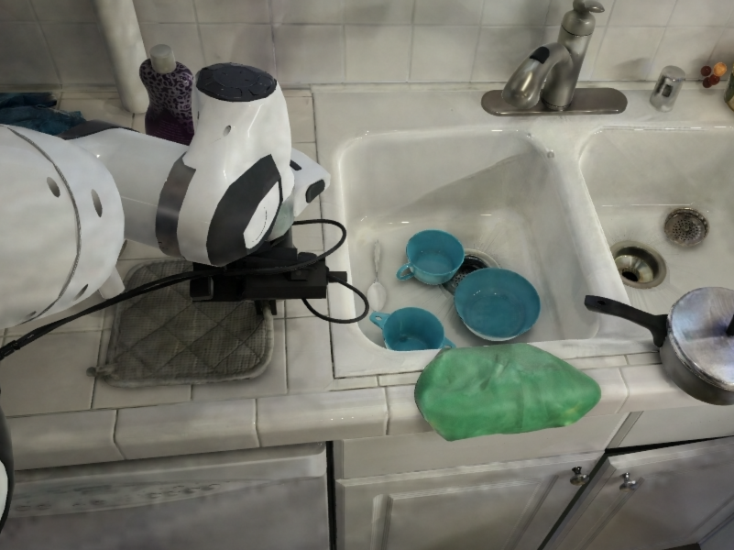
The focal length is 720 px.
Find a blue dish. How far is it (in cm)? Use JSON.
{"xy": [508, 292], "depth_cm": 125.5}
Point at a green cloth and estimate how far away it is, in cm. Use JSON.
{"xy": [458, 390], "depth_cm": 89.7}
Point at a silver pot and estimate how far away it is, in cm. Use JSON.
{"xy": [710, 390], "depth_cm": 90.9}
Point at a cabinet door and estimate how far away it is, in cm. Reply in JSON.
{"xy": [619, 506], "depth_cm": 130.1}
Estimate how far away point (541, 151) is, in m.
1.237
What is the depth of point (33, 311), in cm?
37.3
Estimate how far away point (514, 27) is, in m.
1.201
